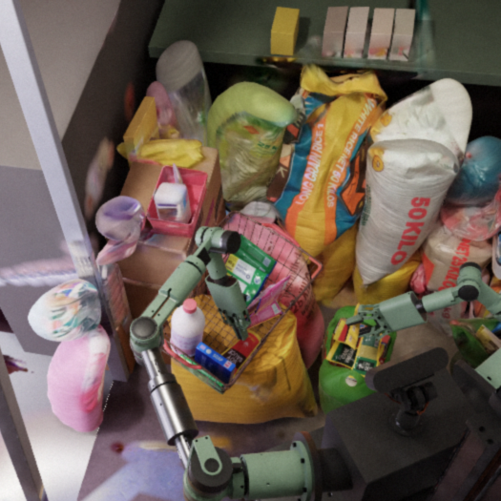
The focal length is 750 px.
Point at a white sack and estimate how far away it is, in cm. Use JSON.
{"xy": [406, 148], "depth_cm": 210.8}
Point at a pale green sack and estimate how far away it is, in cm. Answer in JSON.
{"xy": [231, 126], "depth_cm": 224.5}
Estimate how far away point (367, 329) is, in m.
2.12
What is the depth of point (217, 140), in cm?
232.8
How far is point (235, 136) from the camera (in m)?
2.26
